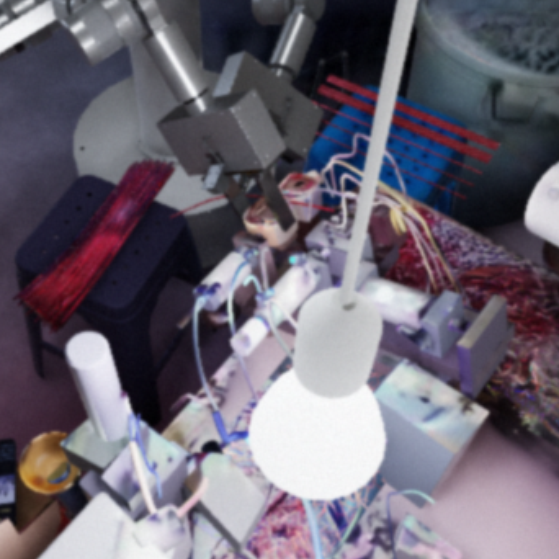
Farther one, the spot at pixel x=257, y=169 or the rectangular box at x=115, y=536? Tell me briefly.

The spot at pixel x=257, y=169 is further.

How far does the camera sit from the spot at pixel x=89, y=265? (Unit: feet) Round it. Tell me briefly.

Depth: 5 feet.

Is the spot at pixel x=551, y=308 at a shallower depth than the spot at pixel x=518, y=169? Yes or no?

yes

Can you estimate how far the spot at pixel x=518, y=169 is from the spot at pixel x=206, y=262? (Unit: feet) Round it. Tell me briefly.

Approximately 3 feet.

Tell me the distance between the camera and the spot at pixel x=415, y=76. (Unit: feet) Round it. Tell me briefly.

The spot at pixel x=415, y=76 sits about 7 feet away.

